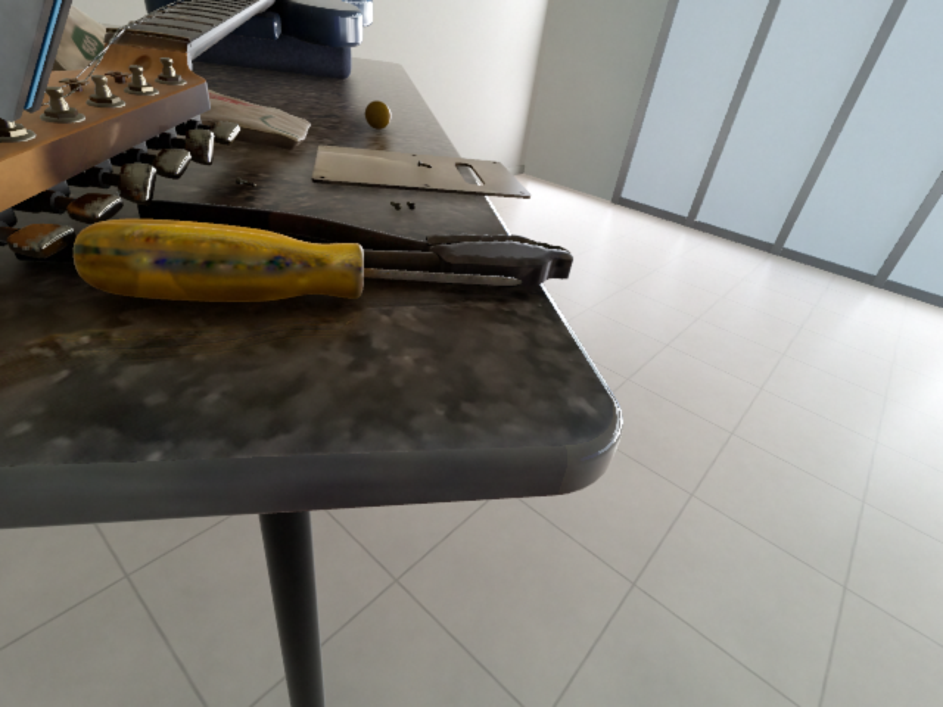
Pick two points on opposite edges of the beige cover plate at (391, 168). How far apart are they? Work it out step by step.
Actual span ≈ 13.8 cm
Edges: (315, 163), (516, 179)
Span in pixels = √((516 − 315)² + (179 − 163)²) = 202 px
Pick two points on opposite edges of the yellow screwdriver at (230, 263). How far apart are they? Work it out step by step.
Actual span ≈ 14.6 cm
Edges: (73, 253), (521, 283)
Span in pixels = √((521 − 73)² + (283 − 253)²) = 449 px
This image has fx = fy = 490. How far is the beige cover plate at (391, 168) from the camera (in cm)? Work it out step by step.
Depth = focal length × actual span ÷ span in pixels = 490 × 13.8 ÷ 202 = 33.5 cm
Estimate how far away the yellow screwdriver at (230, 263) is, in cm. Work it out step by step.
Depth = focal length × actual span ÷ span in pixels = 490 × 14.6 ÷ 449 = 15.9 cm
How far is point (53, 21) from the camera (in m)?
0.13
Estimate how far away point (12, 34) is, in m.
0.12
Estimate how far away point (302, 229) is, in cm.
22.0
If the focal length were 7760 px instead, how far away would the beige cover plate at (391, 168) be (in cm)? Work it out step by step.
Depth = focal length × actual span ÷ span in pixels = 7760 × 13.8 ÷ 202 = 530.1 cm
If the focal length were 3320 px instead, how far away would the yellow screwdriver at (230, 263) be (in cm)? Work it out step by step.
Depth = focal length × actual span ÷ span in pixels = 3320 × 14.6 ÷ 449 = 108.0 cm
